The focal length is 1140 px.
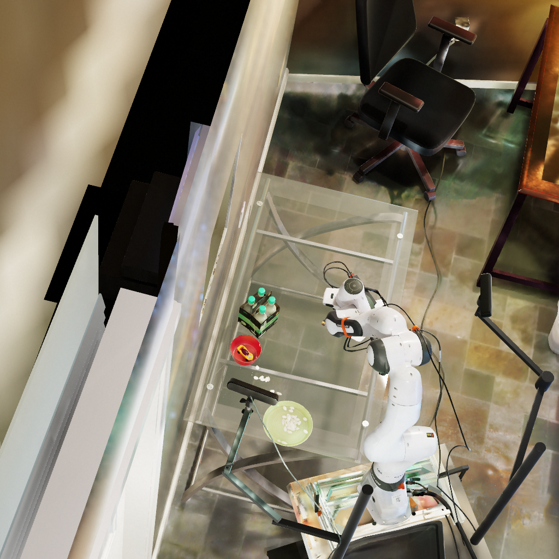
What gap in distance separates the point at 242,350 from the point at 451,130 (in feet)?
6.210

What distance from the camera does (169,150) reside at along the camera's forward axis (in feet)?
19.183

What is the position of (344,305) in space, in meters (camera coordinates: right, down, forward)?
(0.238, 0.095, 4.161)

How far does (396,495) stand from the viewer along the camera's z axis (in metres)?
4.005

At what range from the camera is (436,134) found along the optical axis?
18.316 ft

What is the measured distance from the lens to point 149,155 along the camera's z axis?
19.075 feet

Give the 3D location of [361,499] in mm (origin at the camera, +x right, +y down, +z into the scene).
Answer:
(239, 640, 3327)

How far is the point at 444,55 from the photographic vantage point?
18.942 feet

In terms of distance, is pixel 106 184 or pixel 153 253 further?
pixel 106 184

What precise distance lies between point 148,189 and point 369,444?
1207 mm

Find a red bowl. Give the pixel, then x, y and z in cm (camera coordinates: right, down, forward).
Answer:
(253, 349), at (-10.2, 26.7, 438.5)

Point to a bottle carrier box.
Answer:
[256, 330]

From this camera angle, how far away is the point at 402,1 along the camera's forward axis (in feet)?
18.054

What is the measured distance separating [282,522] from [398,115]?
2606 mm

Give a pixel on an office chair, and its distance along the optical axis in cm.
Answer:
[443, 102], 570.8 cm

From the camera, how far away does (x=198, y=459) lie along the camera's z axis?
486.1 centimetres

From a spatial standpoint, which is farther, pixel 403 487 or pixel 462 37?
pixel 462 37

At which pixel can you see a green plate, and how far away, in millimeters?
(275, 411), 4246 millimeters

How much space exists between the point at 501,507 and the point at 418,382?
1.716 feet

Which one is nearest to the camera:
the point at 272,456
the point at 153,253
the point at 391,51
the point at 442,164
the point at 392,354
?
the point at 392,354

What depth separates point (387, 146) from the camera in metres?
5.900
